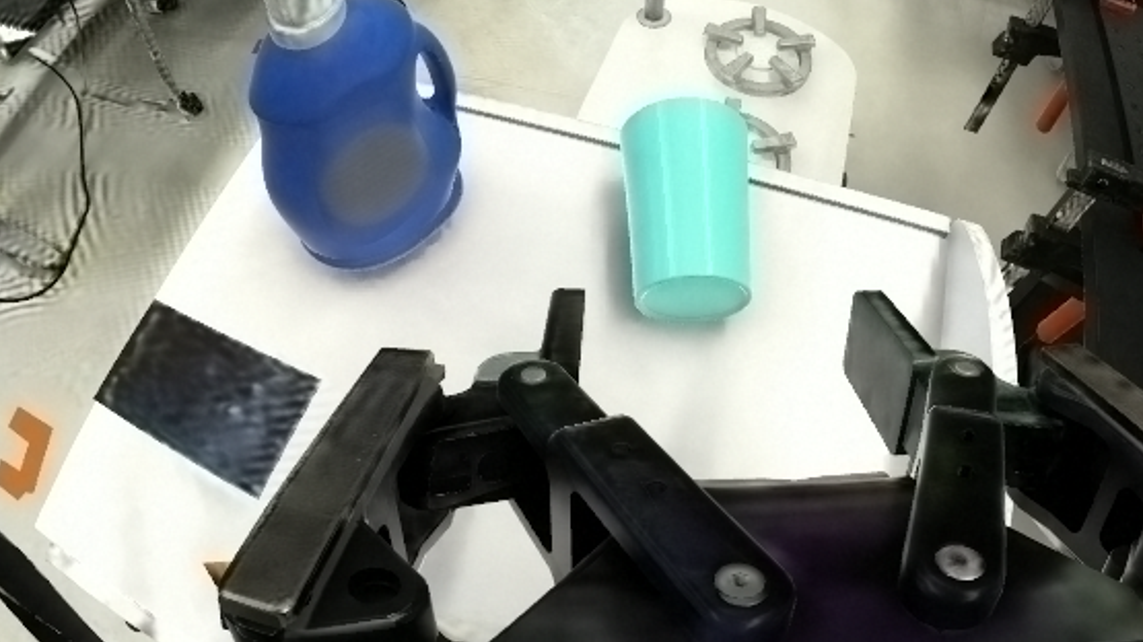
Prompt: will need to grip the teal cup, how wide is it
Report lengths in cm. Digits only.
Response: 4.1

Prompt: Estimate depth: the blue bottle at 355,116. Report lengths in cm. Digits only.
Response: 20.9

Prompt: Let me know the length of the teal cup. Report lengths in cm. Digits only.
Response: 7.9

